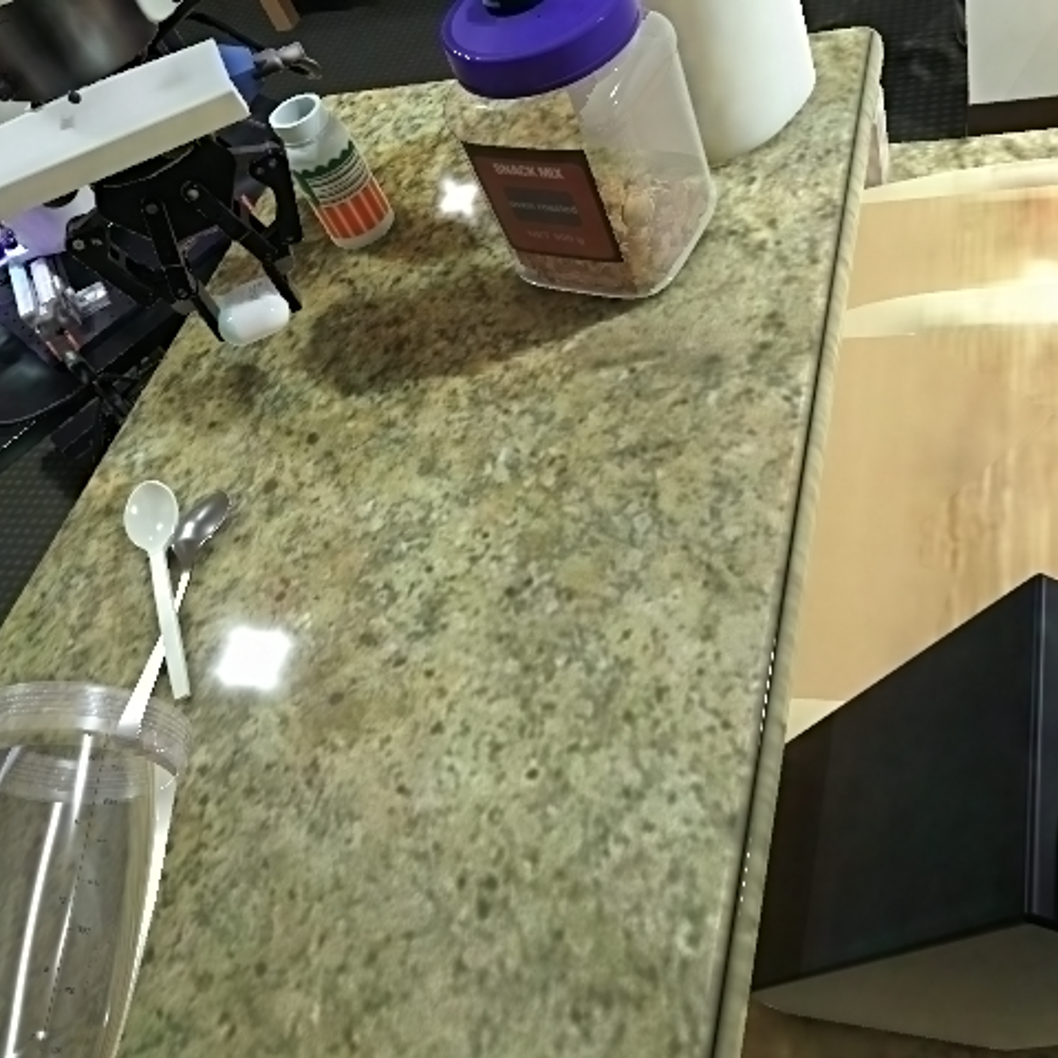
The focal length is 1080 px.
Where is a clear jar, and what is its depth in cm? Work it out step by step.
Pixel: (622, 190)
Opposite edges: (564, 87), (645, 297)
Apparent size = √((645 − 564)² + (297 − 87)²) = 225 px
Actual size ≈ 14.0 cm
Distance from the camera = focal length × actual size ÷ apparent size = 1080 × 14.0 ÷ 225 = 67.2 cm
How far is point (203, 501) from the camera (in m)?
0.68
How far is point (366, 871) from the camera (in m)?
0.52
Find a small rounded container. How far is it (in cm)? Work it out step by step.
Pixel: (261, 309)
Opposite edges: (218, 326), (284, 297)
Apparent size = √((284 − 218)² + (326 − 297)²) = 72 px
Actual size ≈ 4.4 cm
Distance from the camera = focal length × actual size ÷ apparent size = 1080 × 4.4 ÷ 72 = 66.0 cm
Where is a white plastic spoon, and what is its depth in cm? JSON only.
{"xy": [148, 514], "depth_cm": 69.4}
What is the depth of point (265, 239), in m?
0.67
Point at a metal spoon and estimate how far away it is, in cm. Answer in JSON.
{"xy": [195, 525], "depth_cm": 66.2}
